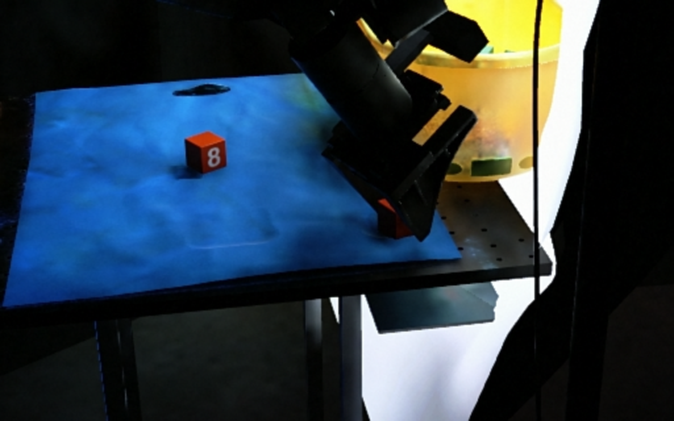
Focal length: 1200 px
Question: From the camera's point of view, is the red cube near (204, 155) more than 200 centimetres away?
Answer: no

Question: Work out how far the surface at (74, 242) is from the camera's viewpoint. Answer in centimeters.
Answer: 107.1

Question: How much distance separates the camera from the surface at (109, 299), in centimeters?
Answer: 98.6

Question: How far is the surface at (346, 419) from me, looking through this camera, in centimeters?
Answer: 120.3

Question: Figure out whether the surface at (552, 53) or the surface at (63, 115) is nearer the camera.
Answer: surface at (552, 53)

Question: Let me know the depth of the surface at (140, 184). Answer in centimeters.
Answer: 117.1

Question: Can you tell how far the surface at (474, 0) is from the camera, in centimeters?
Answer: 134.2

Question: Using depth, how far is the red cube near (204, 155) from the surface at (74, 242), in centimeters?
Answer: 17.3

